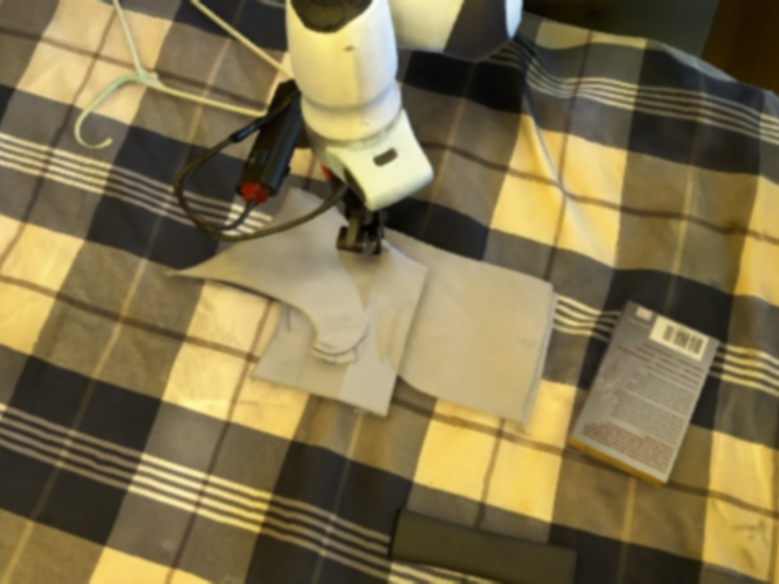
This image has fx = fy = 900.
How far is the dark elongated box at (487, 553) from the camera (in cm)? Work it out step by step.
True span ≈ 18.6 cm
Edges: (391, 532), (574, 572)
Span in pixels = √((574 − 391)² + (572 − 532)²) = 187 px
Depth = focal length × true span / span in pixels = 900 × 18.6 / 187 = 89.5 cm
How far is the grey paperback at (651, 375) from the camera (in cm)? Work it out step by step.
True span ≈ 17.4 cm
Edges: (614, 465), (675, 321)
Span in pixels = √((675 − 614)² + (465 − 321)²) = 156 px
Depth = focal length × true span / span in pixels = 900 × 17.4 / 156 = 100.4 cm
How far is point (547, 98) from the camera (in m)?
1.118
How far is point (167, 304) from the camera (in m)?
1.027
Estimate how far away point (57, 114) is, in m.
1.111
